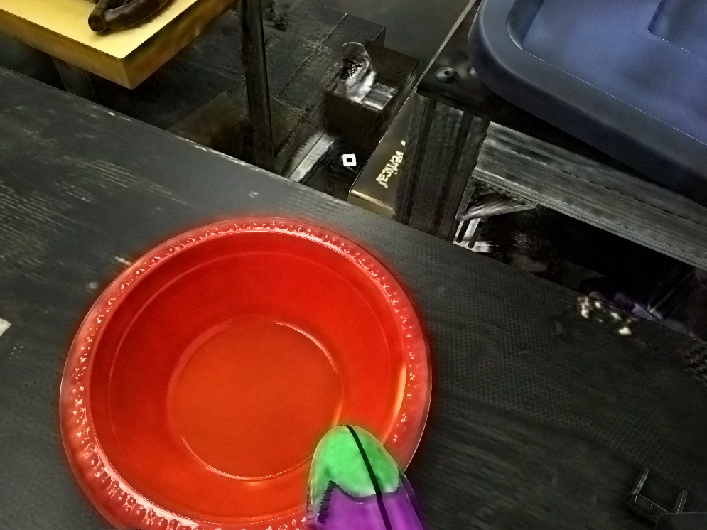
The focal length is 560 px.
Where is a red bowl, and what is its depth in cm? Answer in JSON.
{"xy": [221, 365], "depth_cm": 31.8}
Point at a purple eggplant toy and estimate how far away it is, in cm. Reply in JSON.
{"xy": [356, 525], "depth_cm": 13.2}
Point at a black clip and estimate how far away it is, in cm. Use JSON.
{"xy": [648, 506], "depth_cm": 28.2}
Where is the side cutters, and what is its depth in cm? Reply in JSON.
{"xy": [104, 10], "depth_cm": 43.9}
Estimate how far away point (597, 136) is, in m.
0.283
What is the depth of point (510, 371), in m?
0.331
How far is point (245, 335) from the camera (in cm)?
33.0
